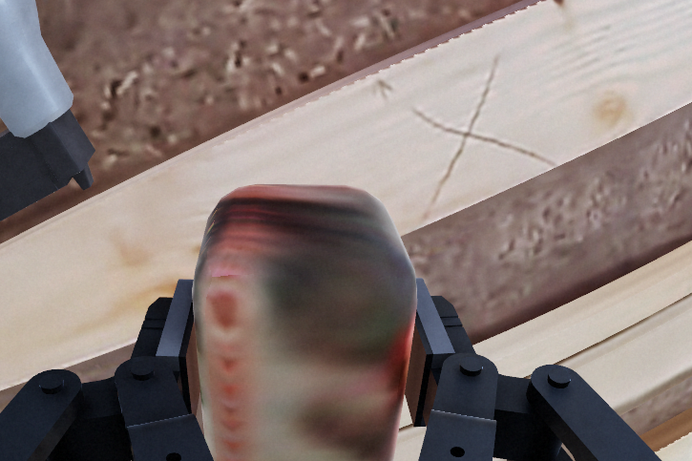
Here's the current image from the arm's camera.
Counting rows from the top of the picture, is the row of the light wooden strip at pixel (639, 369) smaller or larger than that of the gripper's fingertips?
Larger
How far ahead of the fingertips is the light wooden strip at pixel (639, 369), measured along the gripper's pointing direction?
0.086 m
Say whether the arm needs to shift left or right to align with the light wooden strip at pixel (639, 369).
Right
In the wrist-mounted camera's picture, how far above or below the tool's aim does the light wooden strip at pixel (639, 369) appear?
Down by 0.103 m
